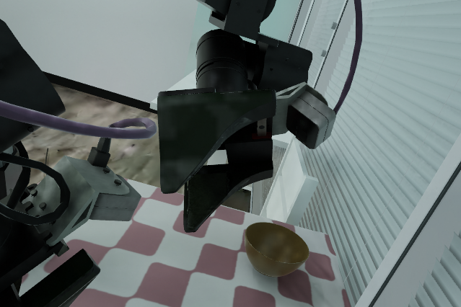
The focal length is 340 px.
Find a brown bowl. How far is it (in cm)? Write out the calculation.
Location: (283, 250)
Edges: (249, 224), (294, 270)
Apparent span = sqrt((294 - 249)^2 + (270 - 224)^2) = 64 px
Physical span: about 11.7 cm
Depth = focal length * physical span / apparent span = 340 * 11.7 / 64 = 62.2 cm
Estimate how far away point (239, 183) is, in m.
0.39
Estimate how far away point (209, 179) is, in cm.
38.4
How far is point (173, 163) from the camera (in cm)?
28.4
